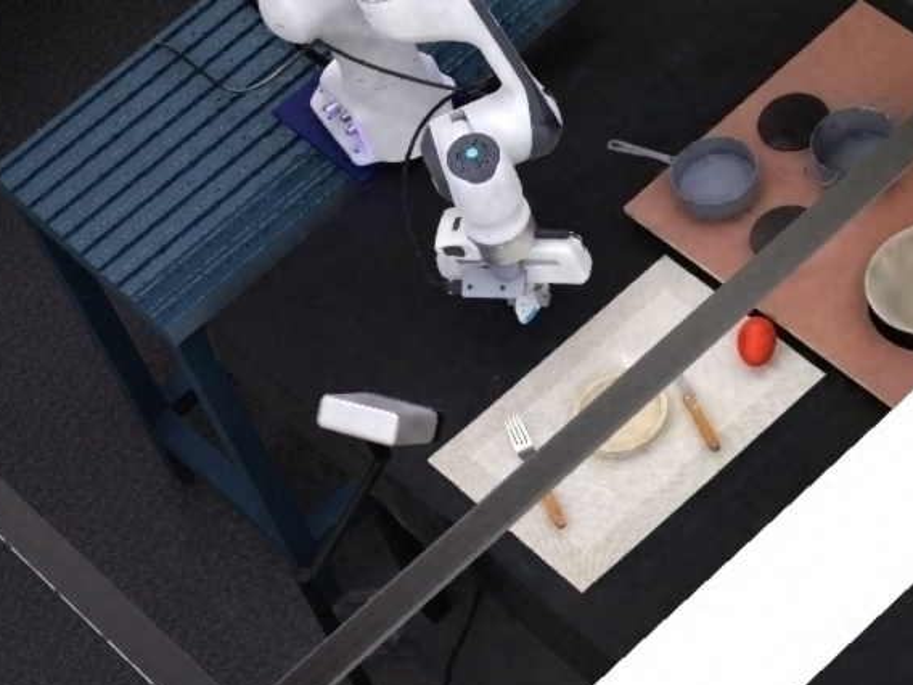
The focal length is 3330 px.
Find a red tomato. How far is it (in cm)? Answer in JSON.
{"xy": [762, 330], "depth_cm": 433.8}
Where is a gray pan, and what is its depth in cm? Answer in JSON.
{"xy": [725, 169], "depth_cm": 451.3}
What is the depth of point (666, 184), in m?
4.531
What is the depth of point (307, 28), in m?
4.418
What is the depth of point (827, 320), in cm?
433.8
